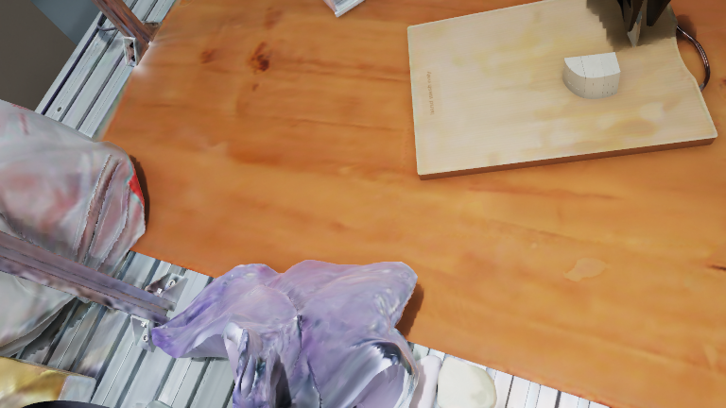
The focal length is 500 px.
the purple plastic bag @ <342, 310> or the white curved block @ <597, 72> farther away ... the white curved block
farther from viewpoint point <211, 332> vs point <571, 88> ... point <571, 88>
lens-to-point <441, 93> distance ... 26 inches
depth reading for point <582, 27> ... 25 inches
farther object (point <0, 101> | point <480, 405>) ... point <0, 101>
